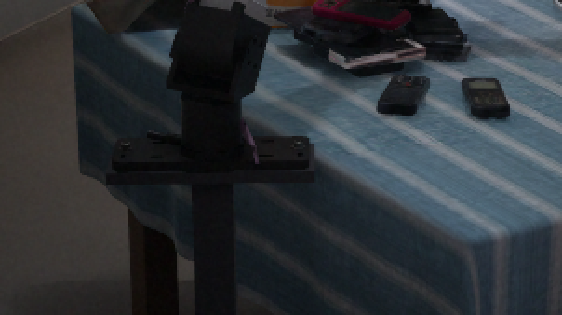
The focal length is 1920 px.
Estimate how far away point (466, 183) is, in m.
1.936
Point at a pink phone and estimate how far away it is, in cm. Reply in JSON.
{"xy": [395, 19], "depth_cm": 226.6}
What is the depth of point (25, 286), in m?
2.772
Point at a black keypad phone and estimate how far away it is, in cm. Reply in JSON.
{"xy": [495, 105], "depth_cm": 211.7}
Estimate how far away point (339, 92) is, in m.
2.179
